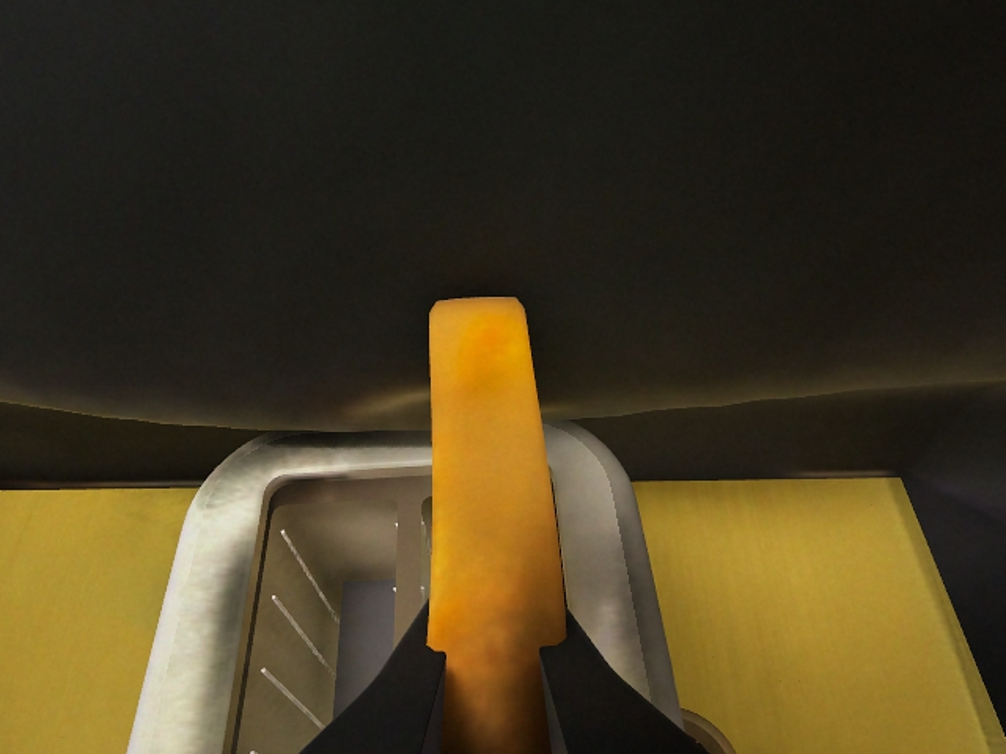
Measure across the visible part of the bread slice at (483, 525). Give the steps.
True span ≈ 1.7 cm
Edge pixels: (432, 525), (556, 525)
Apparent span = 556 - 432 = 124 px
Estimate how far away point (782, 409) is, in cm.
32.9
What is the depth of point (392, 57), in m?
0.099
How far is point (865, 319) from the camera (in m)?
0.160
